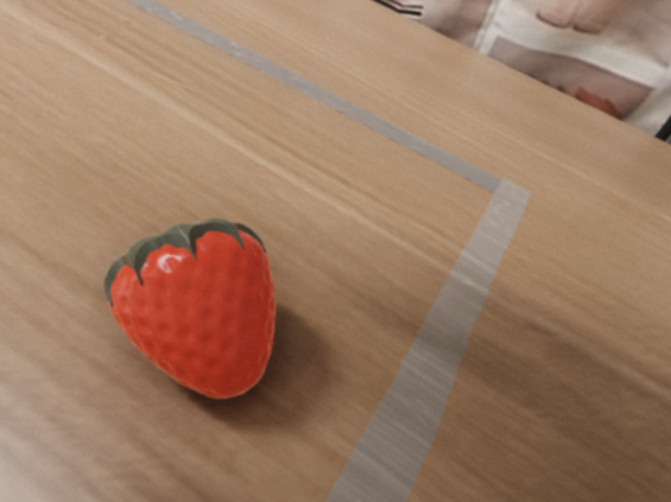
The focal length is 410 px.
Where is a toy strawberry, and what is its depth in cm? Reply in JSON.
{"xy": [221, 326], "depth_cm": 10.0}
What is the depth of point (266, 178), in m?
0.197
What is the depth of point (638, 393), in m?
0.169
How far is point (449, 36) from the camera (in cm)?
45.6
